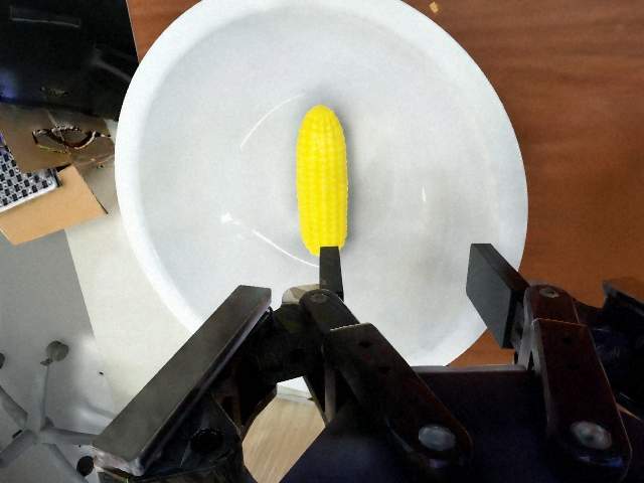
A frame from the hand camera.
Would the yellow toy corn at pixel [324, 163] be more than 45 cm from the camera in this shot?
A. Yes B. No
B
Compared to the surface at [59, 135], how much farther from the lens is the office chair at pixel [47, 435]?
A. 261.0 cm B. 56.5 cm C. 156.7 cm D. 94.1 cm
B
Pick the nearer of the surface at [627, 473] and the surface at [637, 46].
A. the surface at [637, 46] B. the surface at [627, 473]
B
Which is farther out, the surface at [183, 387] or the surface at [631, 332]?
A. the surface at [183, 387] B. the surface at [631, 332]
B
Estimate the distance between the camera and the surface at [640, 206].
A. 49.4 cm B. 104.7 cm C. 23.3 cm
C
